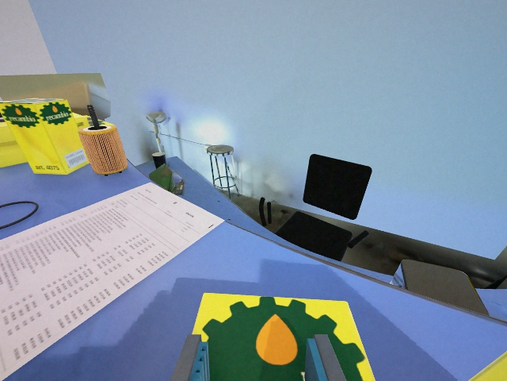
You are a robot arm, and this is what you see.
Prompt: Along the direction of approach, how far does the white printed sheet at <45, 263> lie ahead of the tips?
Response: Around 14.1 cm

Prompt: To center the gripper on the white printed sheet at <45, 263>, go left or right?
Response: Left

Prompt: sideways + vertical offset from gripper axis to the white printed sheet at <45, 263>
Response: Left: 24.0 cm, down: 4.2 cm

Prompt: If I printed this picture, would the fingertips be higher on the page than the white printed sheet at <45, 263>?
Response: No

